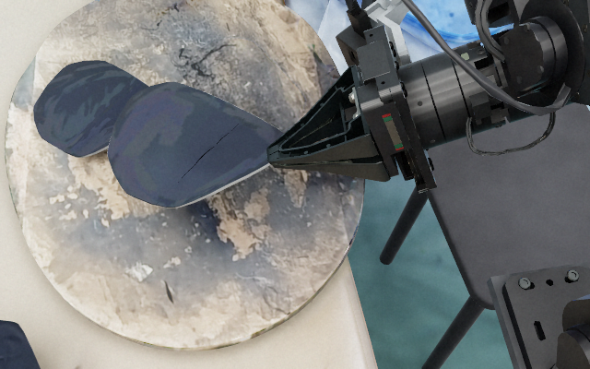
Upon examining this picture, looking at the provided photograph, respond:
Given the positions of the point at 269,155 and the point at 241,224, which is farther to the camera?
the point at 241,224

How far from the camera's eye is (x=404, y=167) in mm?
493

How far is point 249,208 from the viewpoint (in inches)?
21.90

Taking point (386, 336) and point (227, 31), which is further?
point (386, 336)

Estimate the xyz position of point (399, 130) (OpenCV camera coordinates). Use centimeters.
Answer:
(6.4, -3.3, 42.3)

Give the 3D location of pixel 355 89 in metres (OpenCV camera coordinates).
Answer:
(0.040, -0.063, 0.455)

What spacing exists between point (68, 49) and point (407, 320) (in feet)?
2.686

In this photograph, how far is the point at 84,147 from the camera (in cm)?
57.6

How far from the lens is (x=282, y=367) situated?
1.678 ft

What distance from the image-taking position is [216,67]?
623 mm

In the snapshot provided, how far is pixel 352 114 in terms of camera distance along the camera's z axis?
1.529 feet

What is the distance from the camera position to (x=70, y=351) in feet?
1.690

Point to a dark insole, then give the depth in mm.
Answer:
(156, 141), 508 mm

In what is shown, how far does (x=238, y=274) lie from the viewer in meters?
0.530

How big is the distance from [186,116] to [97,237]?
0.398ft

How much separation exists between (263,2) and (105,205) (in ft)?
0.812

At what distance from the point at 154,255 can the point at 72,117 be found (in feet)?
0.485
